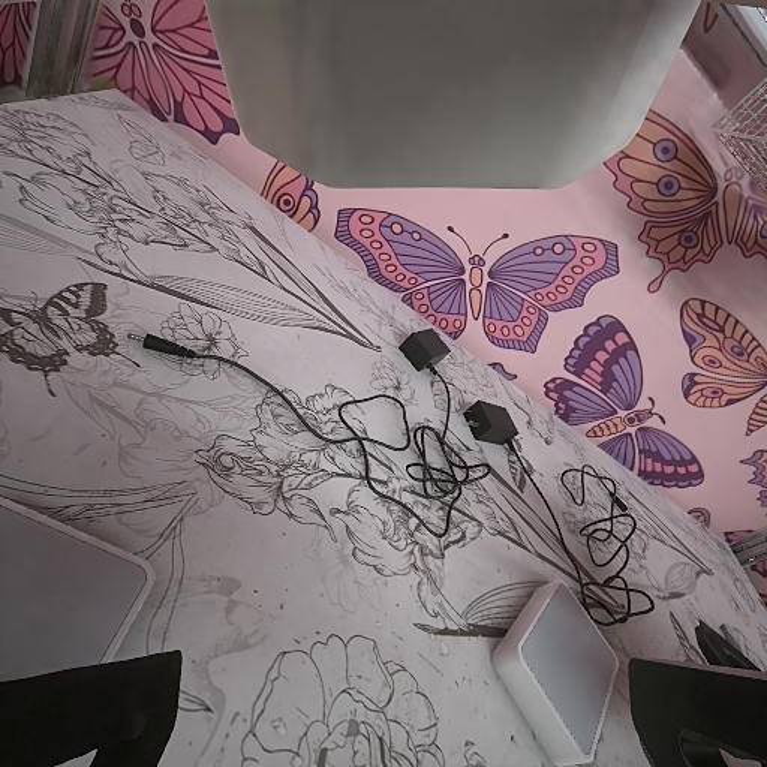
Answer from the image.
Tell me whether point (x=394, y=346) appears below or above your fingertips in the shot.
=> above
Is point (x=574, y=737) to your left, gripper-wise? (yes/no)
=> no
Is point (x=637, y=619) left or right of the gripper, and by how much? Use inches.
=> 9.4 to the right
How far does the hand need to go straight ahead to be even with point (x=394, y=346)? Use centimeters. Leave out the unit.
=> 34.7
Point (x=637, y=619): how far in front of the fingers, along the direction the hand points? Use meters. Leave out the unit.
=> 0.342
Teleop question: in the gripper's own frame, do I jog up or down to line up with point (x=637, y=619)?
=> down
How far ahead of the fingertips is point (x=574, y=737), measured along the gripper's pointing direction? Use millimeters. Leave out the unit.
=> 172
